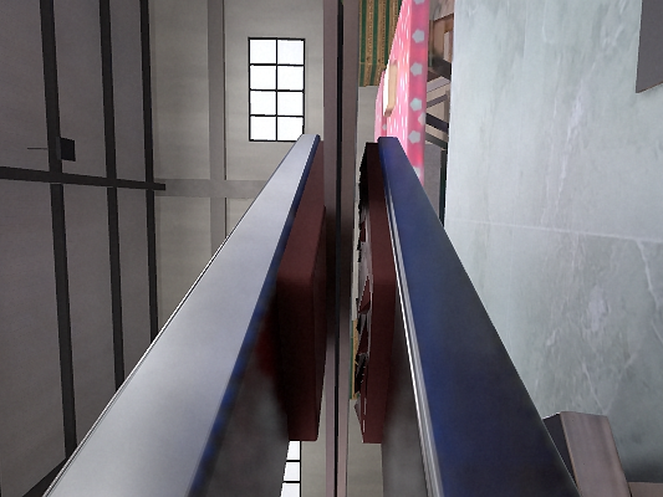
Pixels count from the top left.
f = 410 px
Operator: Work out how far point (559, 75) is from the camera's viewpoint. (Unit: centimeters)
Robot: 49.9 centimeters
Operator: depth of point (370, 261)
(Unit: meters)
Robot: 0.037 meters
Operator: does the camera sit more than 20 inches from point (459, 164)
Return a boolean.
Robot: true
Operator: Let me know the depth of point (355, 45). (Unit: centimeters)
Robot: 3.9 centimeters
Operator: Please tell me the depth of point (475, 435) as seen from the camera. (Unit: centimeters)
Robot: 2.0 centimeters
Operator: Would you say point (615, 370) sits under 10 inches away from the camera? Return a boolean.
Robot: false
